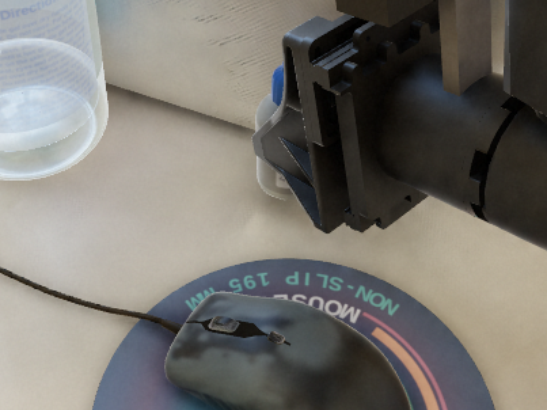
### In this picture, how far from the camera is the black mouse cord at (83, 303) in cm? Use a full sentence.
The z-distance from the camera to the black mouse cord at (83, 303) is 46.6 cm.

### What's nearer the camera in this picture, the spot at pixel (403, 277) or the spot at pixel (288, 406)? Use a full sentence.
For the spot at pixel (403, 277) versus the spot at pixel (288, 406), closer to the camera is the spot at pixel (288, 406).

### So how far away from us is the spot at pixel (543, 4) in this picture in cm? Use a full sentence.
Measured from the camera, the spot at pixel (543, 4) is 27.2 cm away.

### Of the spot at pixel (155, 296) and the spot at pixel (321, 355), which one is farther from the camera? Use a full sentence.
Comparing the spot at pixel (321, 355) with the spot at pixel (155, 296), the object at greater depth is the spot at pixel (155, 296).

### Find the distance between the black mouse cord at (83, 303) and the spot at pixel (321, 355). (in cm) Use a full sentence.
As the crow flies, the black mouse cord at (83, 303) to the spot at pixel (321, 355) is 13.3 cm.

